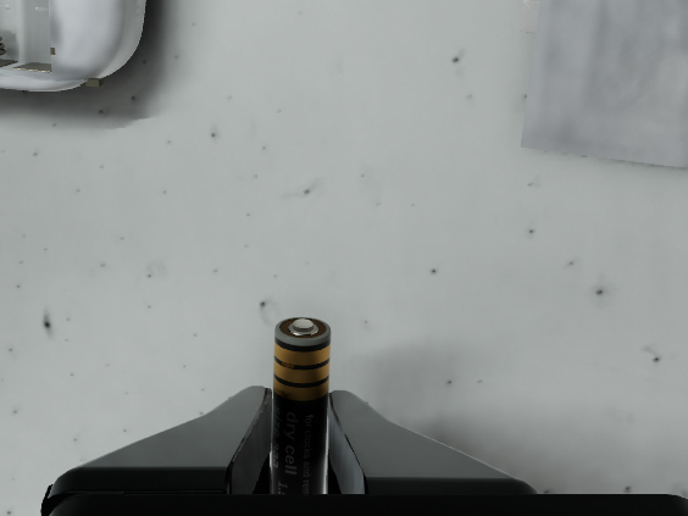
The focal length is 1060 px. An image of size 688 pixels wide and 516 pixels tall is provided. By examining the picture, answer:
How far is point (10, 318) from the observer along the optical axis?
237mm

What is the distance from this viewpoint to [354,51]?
200 millimetres

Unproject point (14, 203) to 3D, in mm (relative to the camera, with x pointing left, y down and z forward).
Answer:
(71, -12, 227)

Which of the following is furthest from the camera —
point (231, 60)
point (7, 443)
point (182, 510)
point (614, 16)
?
point (7, 443)

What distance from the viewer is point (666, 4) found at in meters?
0.183

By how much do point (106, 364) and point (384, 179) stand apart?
78 mm

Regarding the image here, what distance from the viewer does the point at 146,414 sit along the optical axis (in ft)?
0.778

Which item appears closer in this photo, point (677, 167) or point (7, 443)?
point (677, 167)

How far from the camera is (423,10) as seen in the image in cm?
19.5

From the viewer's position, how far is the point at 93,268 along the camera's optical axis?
228 mm

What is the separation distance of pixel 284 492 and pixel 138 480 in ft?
0.270

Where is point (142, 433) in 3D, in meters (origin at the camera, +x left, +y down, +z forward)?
(0.046, 0.040, 0.239)

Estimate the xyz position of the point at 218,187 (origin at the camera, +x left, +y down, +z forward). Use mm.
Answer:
(25, -14, 215)

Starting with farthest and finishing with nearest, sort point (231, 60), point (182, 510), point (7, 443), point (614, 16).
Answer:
point (7, 443) > point (231, 60) > point (614, 16) > point (182, 510)

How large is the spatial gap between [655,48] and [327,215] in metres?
0.069

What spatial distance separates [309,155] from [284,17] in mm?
27

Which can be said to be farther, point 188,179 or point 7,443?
point 7,443

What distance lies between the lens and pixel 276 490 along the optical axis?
19.5cm

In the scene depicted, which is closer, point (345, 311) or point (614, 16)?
point (614, 16)

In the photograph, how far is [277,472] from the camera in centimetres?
19.3

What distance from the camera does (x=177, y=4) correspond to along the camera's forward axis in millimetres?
205

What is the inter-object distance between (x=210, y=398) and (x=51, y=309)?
0.133ft
